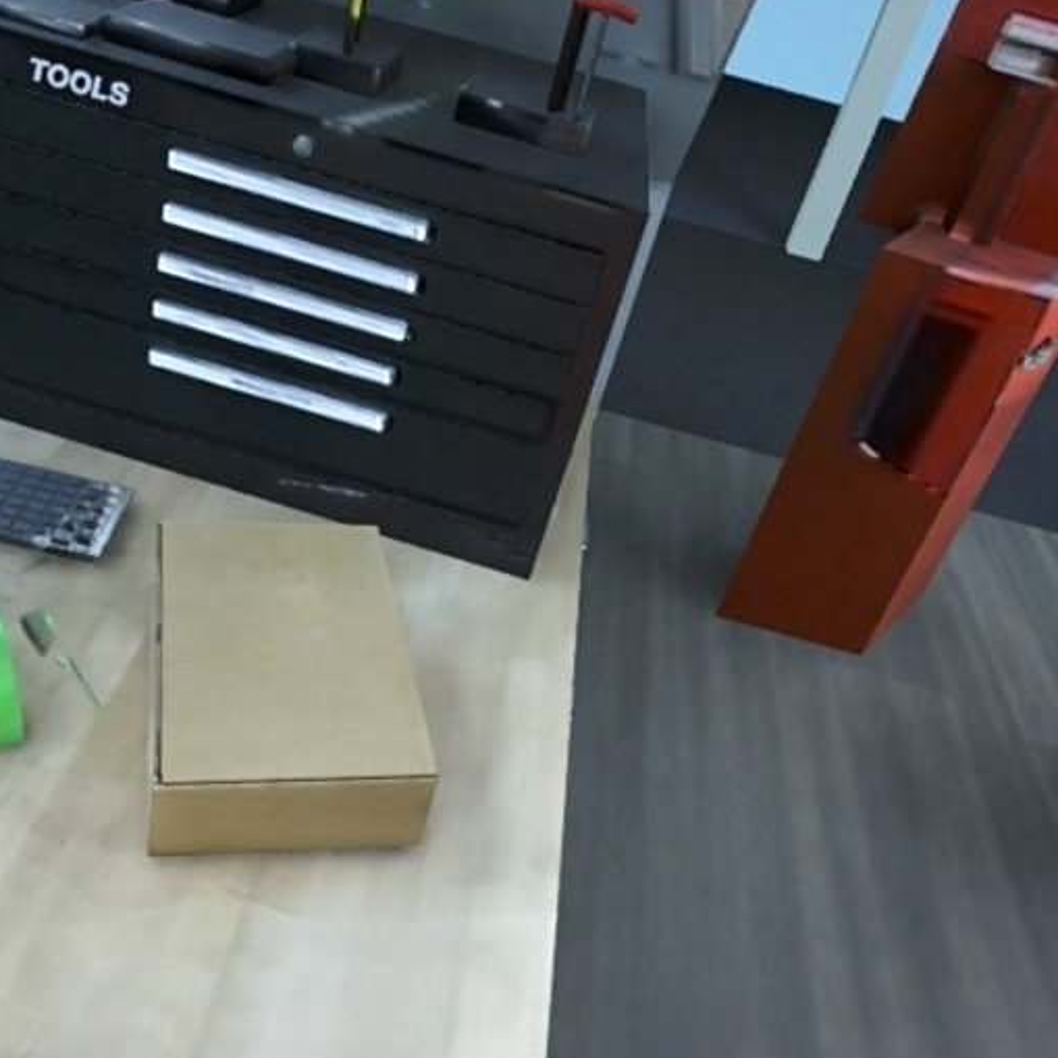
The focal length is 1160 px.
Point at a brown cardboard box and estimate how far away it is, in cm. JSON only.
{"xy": [314, 720], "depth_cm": 90.8}
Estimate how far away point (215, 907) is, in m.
0.854
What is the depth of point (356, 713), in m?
0.922
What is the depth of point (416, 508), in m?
1.252
